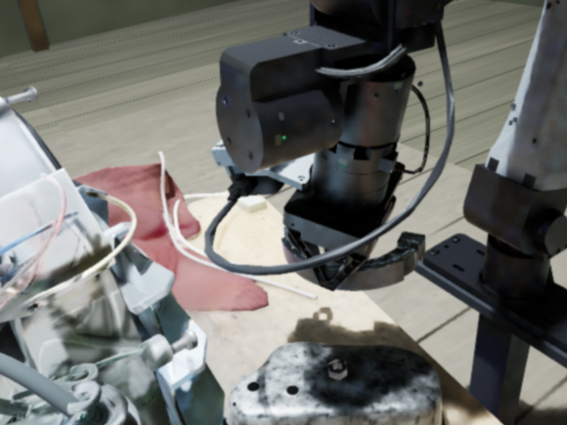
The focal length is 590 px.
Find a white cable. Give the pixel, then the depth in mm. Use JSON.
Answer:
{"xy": [162, 196], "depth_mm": 792}

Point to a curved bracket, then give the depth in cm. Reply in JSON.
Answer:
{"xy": [392, 262], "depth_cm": 48.8}

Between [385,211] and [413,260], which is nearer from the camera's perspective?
[385,211]

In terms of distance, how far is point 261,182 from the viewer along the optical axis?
0.468 metres

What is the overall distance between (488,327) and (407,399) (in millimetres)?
229

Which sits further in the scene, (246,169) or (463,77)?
(463,77)

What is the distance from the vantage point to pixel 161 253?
72.7 centimetres

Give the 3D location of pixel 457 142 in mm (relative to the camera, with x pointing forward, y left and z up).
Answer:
(1605, -472, 191)

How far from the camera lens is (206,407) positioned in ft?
1.019

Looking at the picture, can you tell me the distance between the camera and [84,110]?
83.01 inches

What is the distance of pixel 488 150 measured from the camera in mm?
1543

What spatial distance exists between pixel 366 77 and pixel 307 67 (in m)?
0.041

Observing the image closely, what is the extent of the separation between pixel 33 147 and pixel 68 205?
40 millimetres

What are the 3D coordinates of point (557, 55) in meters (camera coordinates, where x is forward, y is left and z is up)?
(0.486, -0.225, 0.129)

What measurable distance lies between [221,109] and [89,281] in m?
0.159

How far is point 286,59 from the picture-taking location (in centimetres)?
32.8

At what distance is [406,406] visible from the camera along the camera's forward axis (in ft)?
1.523

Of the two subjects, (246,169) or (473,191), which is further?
(473,191)

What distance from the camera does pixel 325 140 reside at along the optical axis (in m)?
0.358
